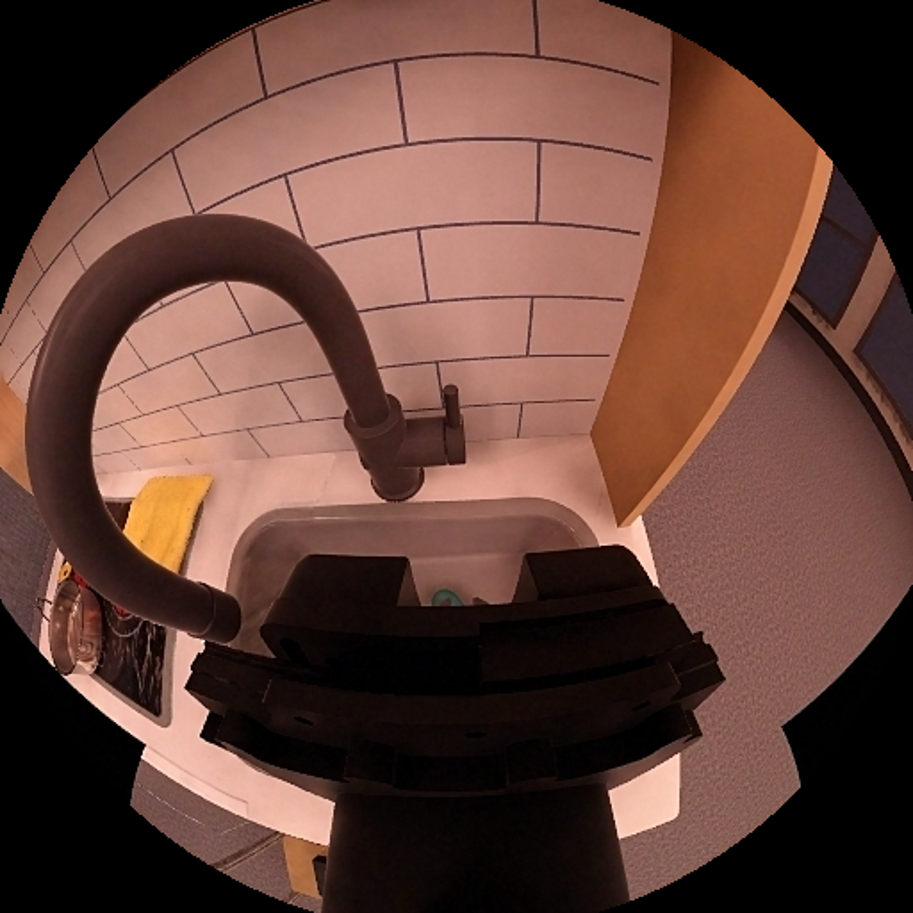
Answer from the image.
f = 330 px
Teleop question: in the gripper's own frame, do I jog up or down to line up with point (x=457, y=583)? Down.
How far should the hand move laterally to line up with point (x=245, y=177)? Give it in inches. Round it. Left 3 inches.
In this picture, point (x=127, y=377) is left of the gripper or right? Left.
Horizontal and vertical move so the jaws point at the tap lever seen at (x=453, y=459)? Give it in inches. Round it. Left 0 inches; up 2 inches.
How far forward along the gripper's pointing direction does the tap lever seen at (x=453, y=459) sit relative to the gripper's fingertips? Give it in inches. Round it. 2 inches.
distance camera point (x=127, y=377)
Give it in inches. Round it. 6 inches.
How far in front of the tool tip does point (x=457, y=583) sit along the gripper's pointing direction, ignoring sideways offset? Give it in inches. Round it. 3 inches.
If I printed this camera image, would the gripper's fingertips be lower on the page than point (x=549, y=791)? No.
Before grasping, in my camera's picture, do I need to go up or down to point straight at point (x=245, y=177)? Up.
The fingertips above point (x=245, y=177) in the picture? No.
